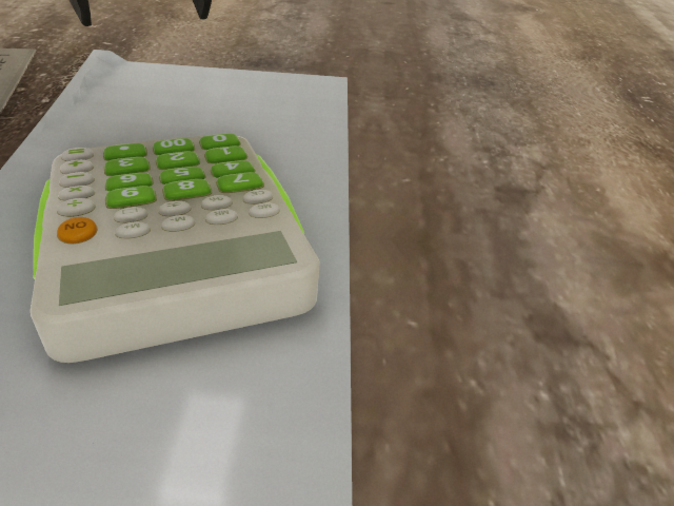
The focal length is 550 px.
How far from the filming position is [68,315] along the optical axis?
189 mm

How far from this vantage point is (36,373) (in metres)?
0.202

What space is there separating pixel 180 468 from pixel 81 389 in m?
0.050

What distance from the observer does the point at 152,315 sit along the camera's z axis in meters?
0.199

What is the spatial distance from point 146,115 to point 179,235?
154 millimetres

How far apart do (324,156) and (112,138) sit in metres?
0.126

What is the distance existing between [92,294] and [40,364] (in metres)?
0.035

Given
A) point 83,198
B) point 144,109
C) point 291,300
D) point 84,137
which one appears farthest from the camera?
point 144,109

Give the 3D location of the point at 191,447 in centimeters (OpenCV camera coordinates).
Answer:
(-4.9, 6.5, 18.5)

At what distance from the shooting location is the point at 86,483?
0.173m

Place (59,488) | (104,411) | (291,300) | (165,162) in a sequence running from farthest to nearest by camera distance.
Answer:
1. (165,162)
2. (291,300)
3. (104,411)
4. (59,488)

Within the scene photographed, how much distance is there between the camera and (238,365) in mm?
211

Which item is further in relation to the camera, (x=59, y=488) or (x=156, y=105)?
(x=156, y=105)

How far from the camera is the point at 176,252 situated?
0.724 feet

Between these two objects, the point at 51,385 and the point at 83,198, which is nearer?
the point at 51,385

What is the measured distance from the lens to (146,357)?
211 mm

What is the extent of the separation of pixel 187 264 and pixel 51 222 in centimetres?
6.8

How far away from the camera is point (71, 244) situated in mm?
223

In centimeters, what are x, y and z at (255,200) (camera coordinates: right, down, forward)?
(-3.7, -2.4, 25.3)

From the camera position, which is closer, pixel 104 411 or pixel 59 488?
pixel 59 488

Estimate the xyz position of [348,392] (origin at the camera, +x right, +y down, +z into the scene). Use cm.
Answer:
(0.4, 5.2, 20.6)

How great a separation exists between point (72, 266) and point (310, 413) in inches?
4.16

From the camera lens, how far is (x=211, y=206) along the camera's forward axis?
247mm
